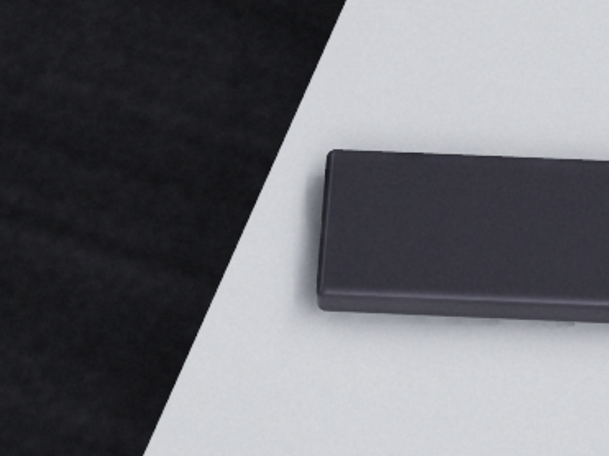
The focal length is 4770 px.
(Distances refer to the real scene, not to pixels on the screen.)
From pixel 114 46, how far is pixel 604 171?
952mm

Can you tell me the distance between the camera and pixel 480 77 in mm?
1483

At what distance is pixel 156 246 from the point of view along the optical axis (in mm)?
2321

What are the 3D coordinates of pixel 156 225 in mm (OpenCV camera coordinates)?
(-72, -1, 2327)

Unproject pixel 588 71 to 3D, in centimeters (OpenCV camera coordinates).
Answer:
(8.8, -4.9, 148.3)

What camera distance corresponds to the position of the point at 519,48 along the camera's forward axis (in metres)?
1.488

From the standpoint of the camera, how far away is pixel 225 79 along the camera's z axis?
2368mm

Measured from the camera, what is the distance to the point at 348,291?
143.2 centimetres

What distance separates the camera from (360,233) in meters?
1.441

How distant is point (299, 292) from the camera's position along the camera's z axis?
144.7cm

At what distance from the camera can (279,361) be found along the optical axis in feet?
4.711
